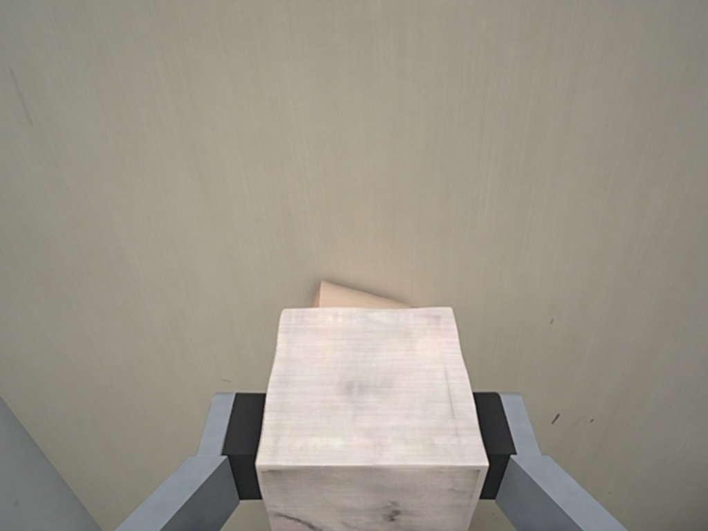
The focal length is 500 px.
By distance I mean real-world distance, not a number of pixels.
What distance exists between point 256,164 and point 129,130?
7.0 centimetres

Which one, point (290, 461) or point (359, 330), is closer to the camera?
point (290, 461)

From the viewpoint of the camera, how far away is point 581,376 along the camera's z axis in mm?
393

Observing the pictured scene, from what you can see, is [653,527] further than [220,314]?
Yes

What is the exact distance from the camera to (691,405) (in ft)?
1.36

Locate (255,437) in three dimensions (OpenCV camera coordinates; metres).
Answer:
(-0.020, 0.035, 0.101)

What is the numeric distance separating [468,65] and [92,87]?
0.634 ft

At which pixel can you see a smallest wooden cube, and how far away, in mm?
[367, 402], 94 mm

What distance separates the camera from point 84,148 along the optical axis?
0.907ft

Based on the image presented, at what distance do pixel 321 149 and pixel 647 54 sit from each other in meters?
0.17

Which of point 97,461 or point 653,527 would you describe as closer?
point 97,461

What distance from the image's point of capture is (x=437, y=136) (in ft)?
0.90

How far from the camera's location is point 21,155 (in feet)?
0.92

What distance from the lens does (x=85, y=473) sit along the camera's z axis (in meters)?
0.47

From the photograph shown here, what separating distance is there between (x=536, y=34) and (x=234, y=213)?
19.1 centimetres

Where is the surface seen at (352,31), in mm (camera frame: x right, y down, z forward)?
(-1, -114, 241)

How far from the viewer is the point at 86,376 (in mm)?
391

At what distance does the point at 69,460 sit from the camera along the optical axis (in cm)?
46.1
